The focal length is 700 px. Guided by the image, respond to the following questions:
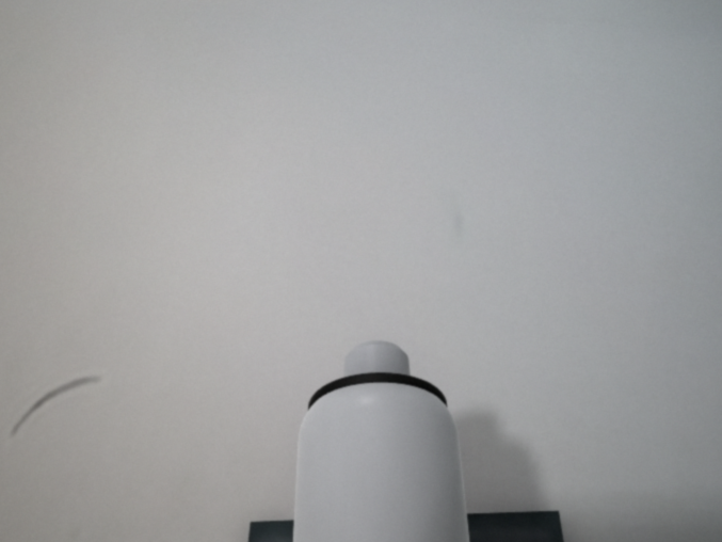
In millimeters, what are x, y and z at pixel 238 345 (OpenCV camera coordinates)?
(-49, 29, 279)

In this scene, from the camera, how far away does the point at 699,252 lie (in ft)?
1.011

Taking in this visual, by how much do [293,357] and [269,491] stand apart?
54 millimetres

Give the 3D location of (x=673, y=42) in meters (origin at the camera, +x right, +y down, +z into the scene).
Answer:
(0.184, -0.134, 0.410)

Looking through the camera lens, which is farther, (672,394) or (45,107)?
(45,107)

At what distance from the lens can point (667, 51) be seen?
15.90 inches

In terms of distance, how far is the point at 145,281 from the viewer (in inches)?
11.79

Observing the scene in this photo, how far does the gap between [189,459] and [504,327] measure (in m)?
0.132

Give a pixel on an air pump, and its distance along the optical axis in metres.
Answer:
(397, 495), 0.132 metres

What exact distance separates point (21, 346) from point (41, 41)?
0.217m

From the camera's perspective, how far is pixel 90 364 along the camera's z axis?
0.898 feet

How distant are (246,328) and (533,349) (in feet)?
0.378

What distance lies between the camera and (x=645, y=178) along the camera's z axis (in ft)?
1.108

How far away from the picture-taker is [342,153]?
1.148ft

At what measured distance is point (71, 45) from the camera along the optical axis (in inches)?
16.09

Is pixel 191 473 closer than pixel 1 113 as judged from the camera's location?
Yes

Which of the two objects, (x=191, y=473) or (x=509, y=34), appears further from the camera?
(x=509, y=34)

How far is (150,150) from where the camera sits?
0.351 metres
